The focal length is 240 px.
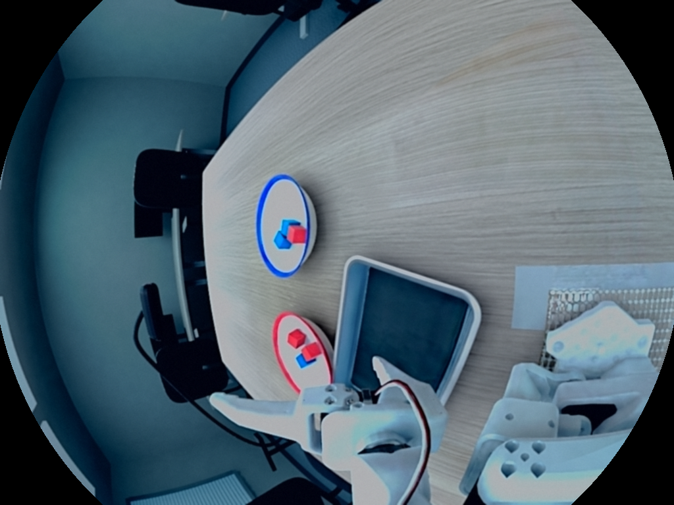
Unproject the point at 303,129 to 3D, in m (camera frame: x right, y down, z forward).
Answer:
(-0.049, -0.182, 0.315)

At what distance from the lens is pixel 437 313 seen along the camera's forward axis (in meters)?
0.192

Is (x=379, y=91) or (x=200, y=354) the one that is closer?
(x=379, y=91)

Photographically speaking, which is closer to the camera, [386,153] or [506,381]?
[506,381]

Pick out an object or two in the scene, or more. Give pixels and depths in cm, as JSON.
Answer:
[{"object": "white dish", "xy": [276, 208], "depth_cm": 35.6}]

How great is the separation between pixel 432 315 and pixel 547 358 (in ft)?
0.371

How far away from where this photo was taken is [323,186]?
29.4cm

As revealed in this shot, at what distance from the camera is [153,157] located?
4.067 ft

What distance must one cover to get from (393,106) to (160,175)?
1731mm

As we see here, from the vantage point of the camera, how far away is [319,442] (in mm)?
109

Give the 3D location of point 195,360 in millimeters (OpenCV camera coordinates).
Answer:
(-1095, 835, 1486)

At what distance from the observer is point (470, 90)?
147mm

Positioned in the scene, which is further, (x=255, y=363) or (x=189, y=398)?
(x=255, y=363)

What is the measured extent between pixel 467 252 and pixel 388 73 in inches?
7.97

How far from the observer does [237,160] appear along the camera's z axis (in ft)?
1.687

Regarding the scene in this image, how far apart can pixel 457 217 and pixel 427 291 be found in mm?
70

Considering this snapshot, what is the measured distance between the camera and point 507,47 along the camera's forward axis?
109 millimetres

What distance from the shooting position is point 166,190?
4.316 ft
